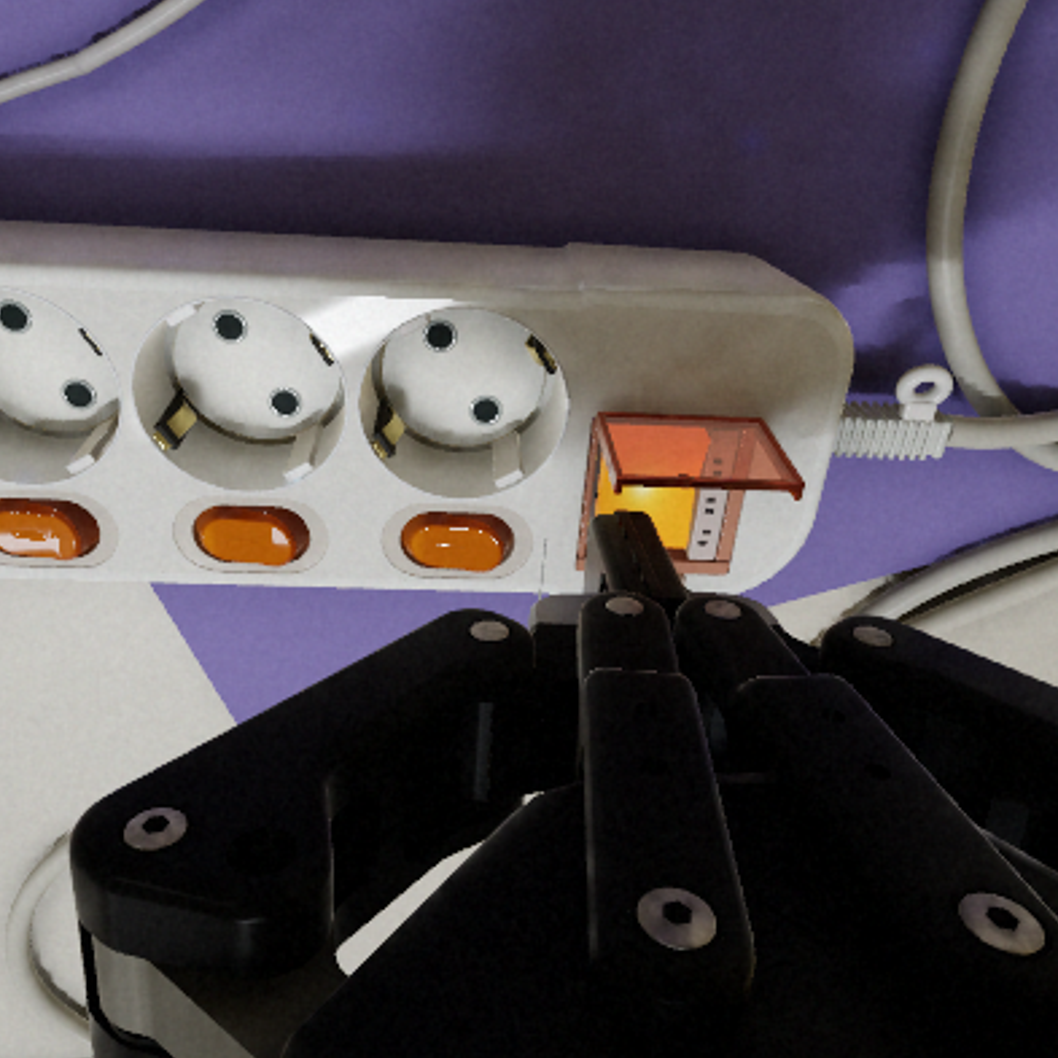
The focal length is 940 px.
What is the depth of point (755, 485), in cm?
15.8
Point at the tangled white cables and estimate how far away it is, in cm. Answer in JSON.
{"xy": [1032, 434], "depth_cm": 21.5}
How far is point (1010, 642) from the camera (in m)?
0.265
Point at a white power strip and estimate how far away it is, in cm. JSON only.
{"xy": [453, 410], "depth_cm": 19.8}
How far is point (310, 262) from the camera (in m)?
0.175
